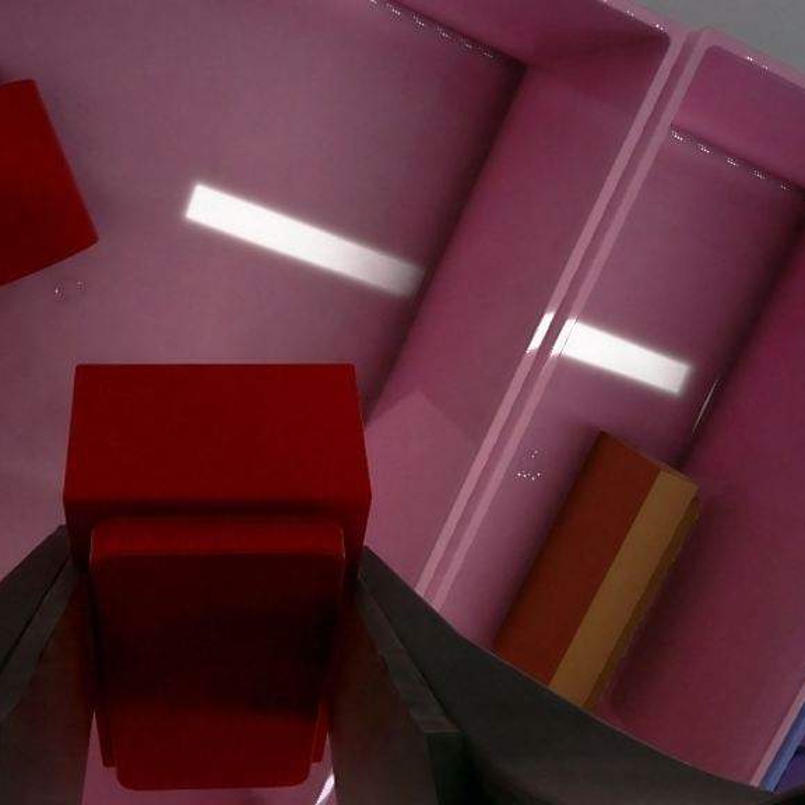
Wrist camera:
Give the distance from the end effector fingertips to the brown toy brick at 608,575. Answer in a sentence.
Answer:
The Euclidean distance from the gripper fingertips to the brown toy brick at 608,575 is 12.4 centimeters.
